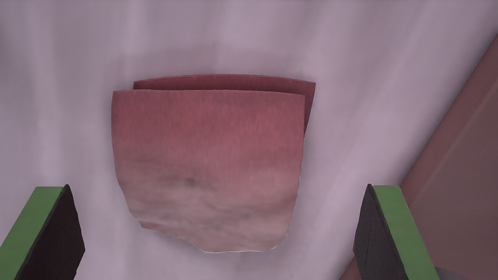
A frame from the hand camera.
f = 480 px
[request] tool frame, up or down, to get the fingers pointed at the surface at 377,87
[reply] up
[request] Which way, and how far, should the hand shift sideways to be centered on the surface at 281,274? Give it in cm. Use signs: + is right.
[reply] 2.2
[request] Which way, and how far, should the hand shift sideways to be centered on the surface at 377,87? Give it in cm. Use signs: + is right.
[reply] 4.4
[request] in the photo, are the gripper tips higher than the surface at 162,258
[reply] yes
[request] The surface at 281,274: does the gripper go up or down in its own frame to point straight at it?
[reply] down
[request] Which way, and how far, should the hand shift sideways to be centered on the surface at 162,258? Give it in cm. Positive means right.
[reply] -2.5
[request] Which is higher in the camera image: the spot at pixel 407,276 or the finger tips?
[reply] the finger tips
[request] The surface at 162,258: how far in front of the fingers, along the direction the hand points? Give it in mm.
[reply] 21
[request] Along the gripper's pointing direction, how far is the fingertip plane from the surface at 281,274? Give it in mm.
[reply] 24
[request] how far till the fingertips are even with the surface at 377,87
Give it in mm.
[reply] 7
